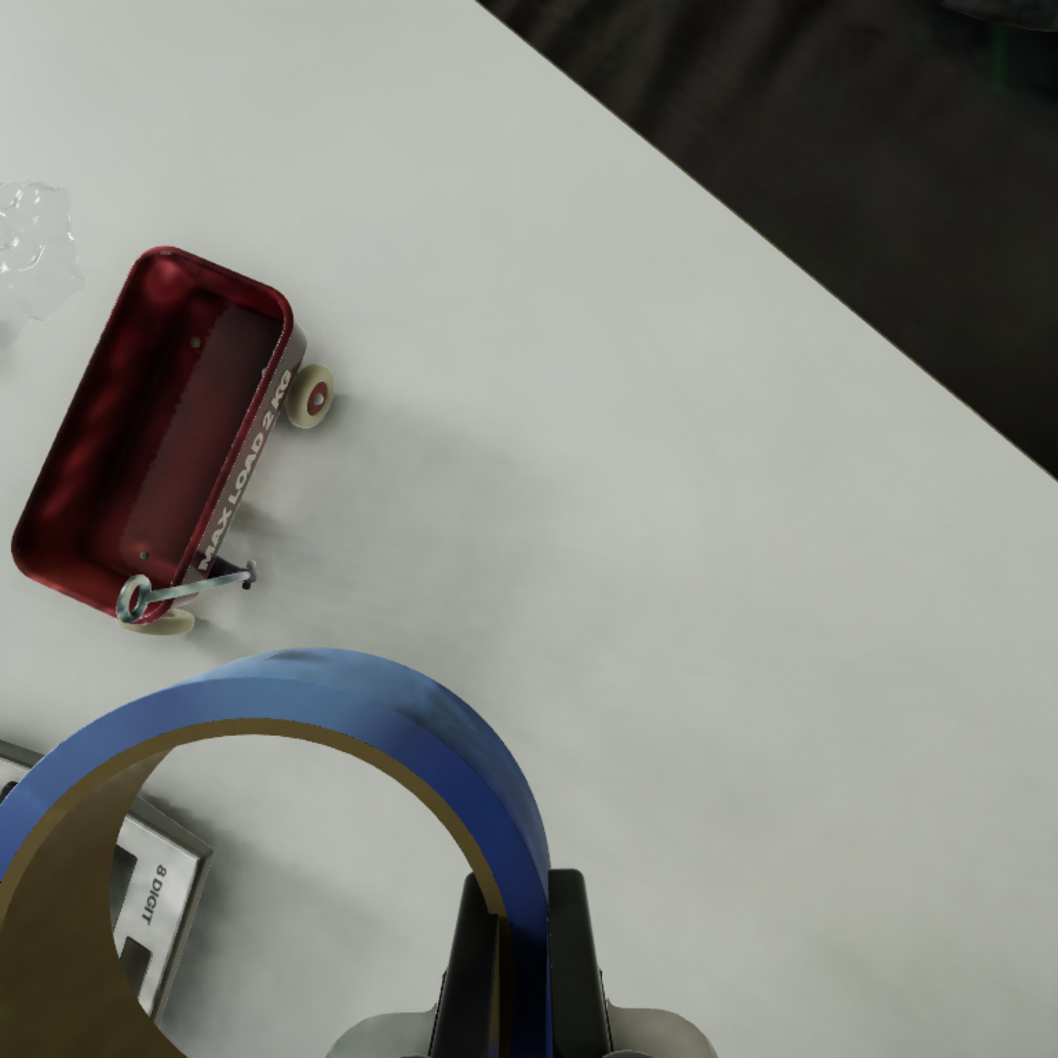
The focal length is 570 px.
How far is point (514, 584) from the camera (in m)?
0.193
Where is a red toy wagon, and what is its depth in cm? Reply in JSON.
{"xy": [192, 431], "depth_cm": 17.4}
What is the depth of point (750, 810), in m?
0.188
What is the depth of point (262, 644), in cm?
19.6
